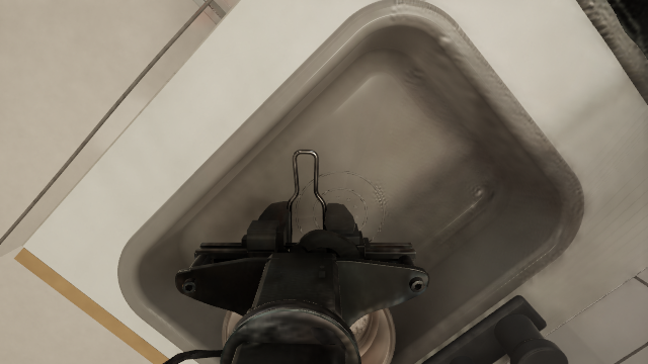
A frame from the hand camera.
1. Between the spot at (509, 134) and the spot at (455, 249), which is nearer the lens?
the spot at (509, 134)
2. Between the spot at (637, 319) and the spot at (227, 304), which is nearer the lens?
the spot at (227, 304)
3. Between the spot at (214, 323) and the spot at (636, 63), which is nearer the lens?
the spot at (636, 63)
